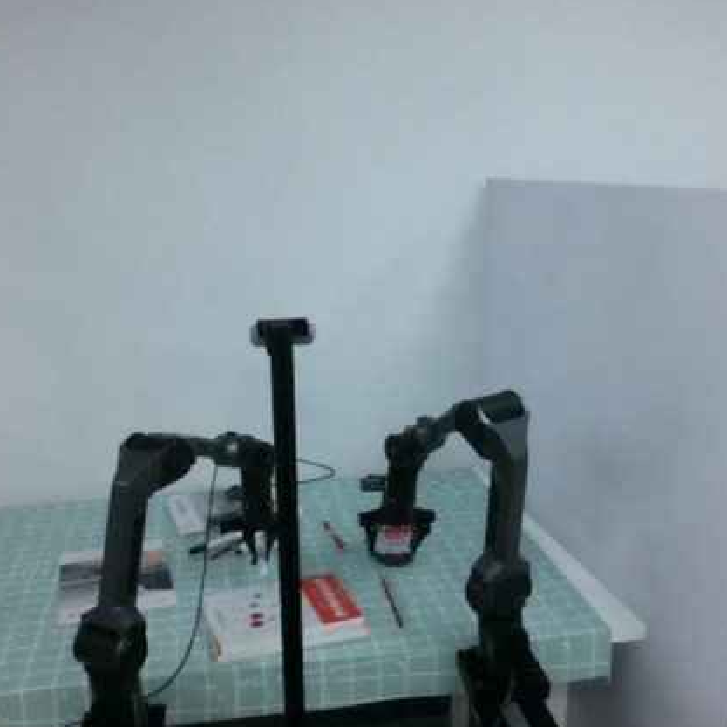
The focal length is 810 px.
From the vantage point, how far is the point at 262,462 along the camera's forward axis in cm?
143.0

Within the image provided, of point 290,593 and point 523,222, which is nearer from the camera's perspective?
point 290,593

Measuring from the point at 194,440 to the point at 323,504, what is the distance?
739 mm

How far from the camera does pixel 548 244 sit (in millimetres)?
1695

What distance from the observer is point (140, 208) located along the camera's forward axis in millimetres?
1844

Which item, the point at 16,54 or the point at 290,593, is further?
the point at 16,54

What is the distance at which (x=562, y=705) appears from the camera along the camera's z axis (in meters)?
1.470

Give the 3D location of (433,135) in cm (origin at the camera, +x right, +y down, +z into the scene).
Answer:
(16.5, -53.9, 193.7)

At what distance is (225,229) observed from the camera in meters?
1.892

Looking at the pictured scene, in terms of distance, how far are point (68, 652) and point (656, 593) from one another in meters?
1.002

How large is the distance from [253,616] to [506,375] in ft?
2.830

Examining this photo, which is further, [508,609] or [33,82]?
[33,82]

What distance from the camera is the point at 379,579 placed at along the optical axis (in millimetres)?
1581

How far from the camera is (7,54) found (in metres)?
1.721

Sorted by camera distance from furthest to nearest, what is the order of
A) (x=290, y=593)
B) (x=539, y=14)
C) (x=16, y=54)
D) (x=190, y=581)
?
1. (x=539, y=14)
2. (x=16, y=54)
3. (x=190, y=581)
4. (x=290, y=593)

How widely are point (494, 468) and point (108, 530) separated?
56.9 cm

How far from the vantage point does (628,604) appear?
1475 mm

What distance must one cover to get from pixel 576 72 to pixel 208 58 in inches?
34.17

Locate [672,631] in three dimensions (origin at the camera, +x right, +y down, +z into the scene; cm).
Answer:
(51.7, 45.0, 134.7)

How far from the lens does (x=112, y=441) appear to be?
76.99 inches

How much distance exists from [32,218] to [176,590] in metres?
0.875

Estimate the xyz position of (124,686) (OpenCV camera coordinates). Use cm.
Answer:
(-33.8, 45.8, 114.6)

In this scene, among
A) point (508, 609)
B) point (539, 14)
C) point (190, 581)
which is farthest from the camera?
point (539, 14)
